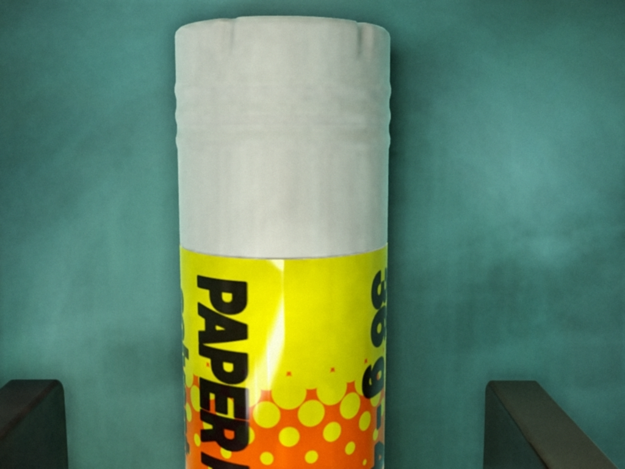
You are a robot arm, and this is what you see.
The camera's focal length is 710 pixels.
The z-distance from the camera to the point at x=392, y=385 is 5.0 inches.
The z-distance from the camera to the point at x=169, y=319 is 4.9 inches.
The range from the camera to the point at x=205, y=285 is 3.6 inches.
